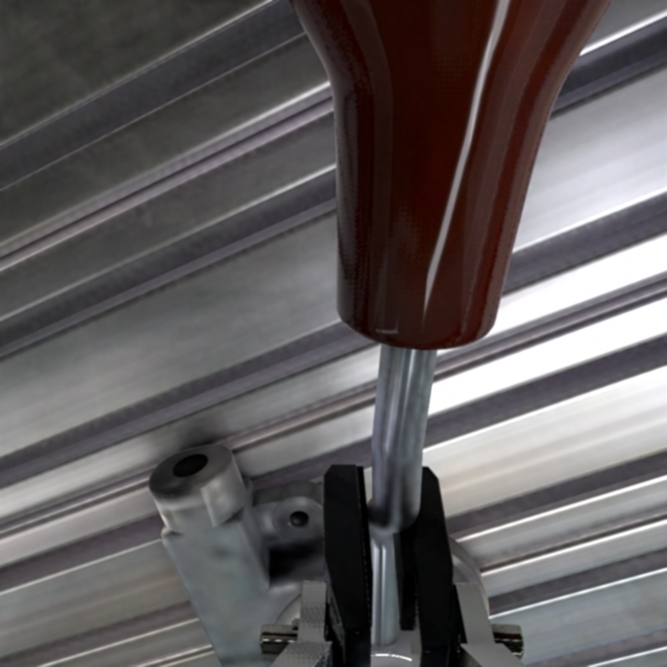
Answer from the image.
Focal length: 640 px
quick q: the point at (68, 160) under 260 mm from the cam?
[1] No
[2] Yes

2

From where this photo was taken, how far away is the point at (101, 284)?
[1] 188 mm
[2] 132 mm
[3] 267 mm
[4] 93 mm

1

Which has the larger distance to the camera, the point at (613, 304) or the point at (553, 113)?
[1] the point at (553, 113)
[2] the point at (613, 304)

2

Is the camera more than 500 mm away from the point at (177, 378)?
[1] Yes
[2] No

2

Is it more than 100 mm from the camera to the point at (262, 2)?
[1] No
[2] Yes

2

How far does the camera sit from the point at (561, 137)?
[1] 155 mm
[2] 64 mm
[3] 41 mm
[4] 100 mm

1

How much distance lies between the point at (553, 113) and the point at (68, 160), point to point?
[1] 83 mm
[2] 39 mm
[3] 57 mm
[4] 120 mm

4

